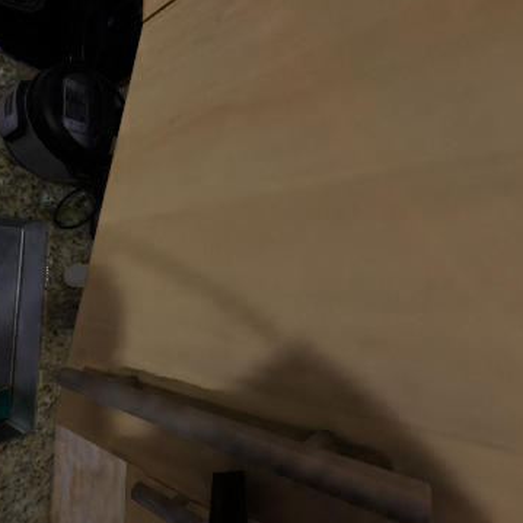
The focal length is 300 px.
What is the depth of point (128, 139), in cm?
28.5
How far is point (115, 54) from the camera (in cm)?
73.8
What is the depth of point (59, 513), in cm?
72.8
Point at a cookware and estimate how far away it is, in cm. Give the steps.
Pixel: (96, 111)
Edges: (51, 145), (111, 84)
Size in the image = sqrt((111 - 51)**2 + (145 - 84)**2) = 86 px
Real size ~ 18.5 cm
Distance from the camera = focal length * real size / size in the image = 300 * 18.5 / 86 = 64.5 cm
